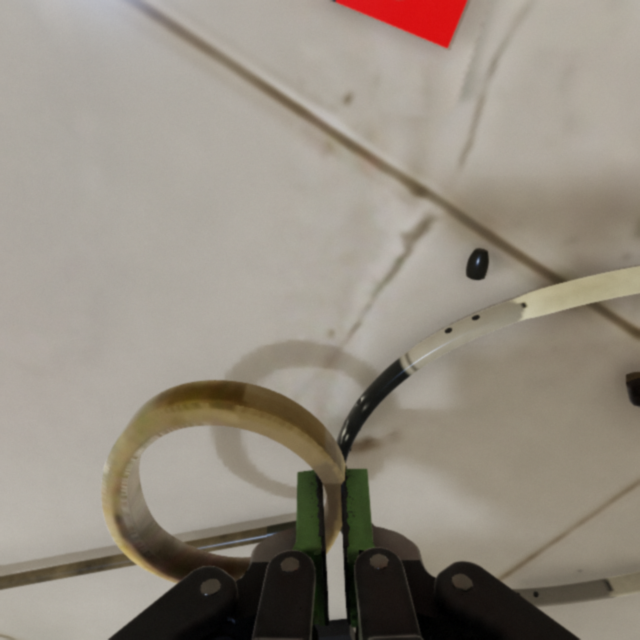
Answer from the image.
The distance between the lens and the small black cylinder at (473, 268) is 161mm.
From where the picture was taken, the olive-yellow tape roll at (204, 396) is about 129mm away.
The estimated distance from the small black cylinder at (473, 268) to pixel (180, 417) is 112mm.
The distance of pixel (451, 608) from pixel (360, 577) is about 20mm.
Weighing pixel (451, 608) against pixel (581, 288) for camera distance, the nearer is pixel (451, 608).
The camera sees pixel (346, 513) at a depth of 127mm.
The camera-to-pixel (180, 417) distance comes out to 130mm.
